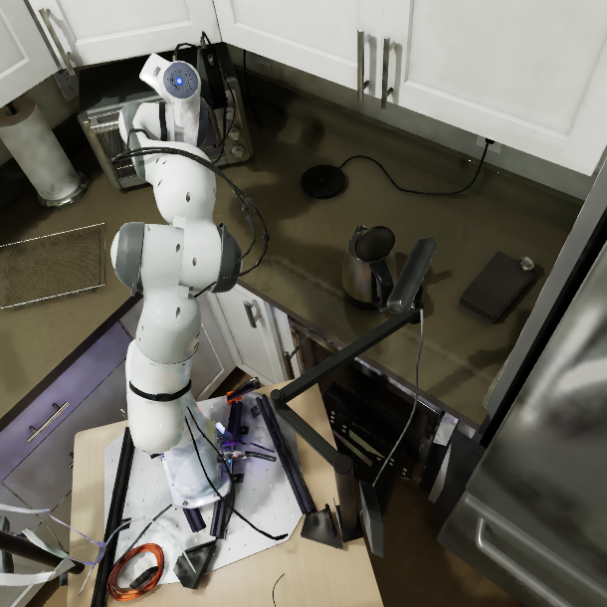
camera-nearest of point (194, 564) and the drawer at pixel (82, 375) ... point (194, 564)
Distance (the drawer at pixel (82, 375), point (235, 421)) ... 45 cm
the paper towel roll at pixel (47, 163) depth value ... 156 cm
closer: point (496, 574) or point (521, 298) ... point (521, 298)
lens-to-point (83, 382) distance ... 149 cm
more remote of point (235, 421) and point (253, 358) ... point (253, 358)
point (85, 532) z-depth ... 131 cm
